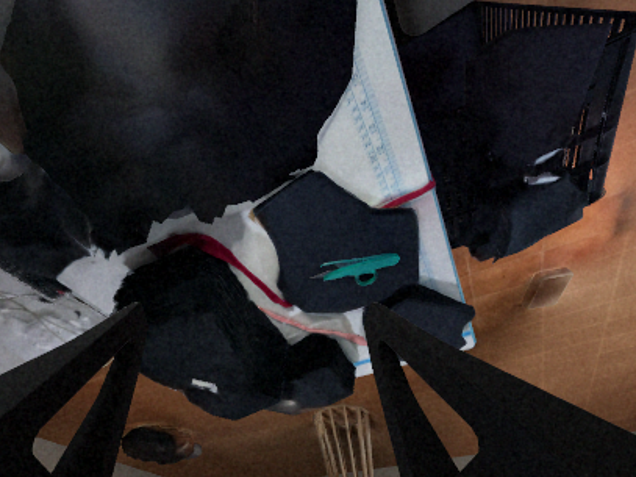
The front-to-back separation from the point at (150, 271) back to the dark cloth at (503, 88) is 0.207 m.
As for the point at (74, 127) and the point at (228, 276), the farther away is the point at (228, 276).
A string stretched from the dark cloth at (503, 88) to the point at (483, 83) would measure 0.030 m.
Measured in 3D, the distance from the point at (246, 377) to the point at (74, 127) is 0.350 m.
The point at (246, 377) sits 0.391 m from the camera.
Depth-wise, of the point at (505, 412) and the point at (483, 83), the nearer is the point at (505, 412).
By my estimate, the point at (30, 454) is 0.045 m from the camera.
